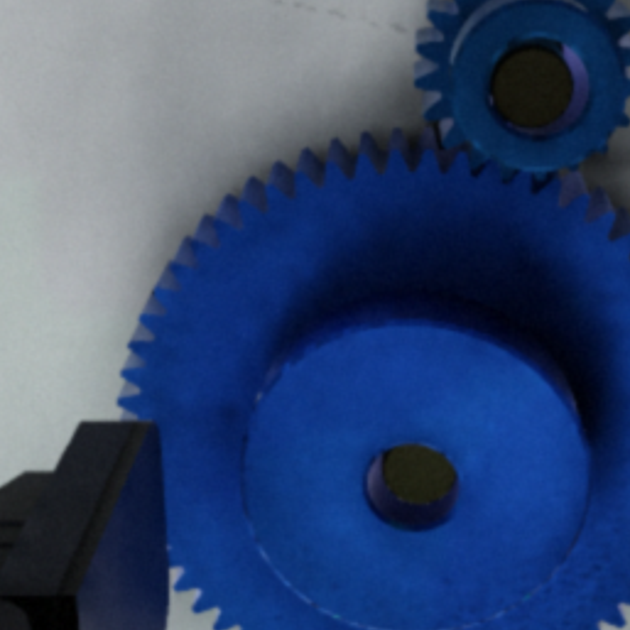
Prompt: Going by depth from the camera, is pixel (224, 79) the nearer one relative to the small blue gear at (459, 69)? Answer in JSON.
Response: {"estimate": false}

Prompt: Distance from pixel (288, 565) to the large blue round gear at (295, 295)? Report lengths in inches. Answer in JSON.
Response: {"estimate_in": 1.1}

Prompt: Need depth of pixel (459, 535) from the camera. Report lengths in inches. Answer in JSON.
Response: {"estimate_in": 6.3}

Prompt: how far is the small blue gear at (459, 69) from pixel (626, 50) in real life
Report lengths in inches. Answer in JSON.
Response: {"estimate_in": 0.7}

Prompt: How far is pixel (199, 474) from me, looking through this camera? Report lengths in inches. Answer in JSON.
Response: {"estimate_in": 6.7}

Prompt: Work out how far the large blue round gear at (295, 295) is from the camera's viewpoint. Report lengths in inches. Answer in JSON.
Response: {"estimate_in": 6.5}

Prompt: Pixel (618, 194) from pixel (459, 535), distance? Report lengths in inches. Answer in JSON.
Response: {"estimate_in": 1.6}

